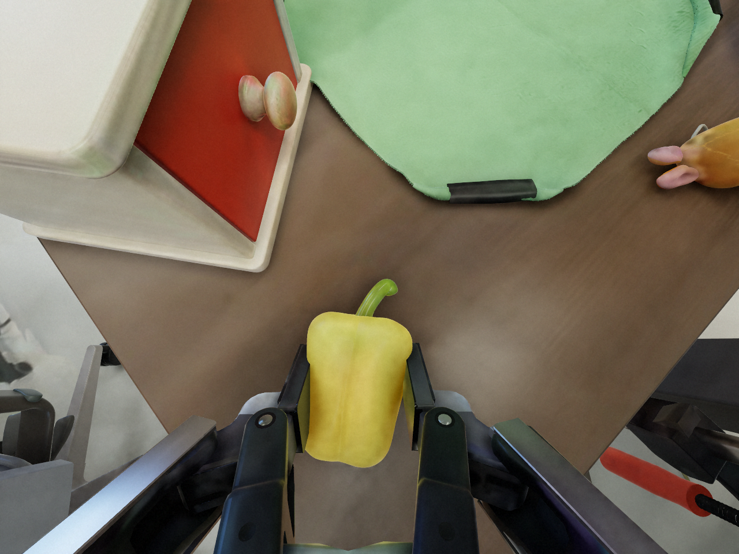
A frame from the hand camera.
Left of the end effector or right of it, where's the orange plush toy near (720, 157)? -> Right
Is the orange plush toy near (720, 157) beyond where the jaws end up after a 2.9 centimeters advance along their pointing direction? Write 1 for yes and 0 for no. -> 1
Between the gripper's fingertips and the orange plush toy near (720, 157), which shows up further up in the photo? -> The orange plush toy near (720, 157)
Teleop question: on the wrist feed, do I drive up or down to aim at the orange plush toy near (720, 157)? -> Up
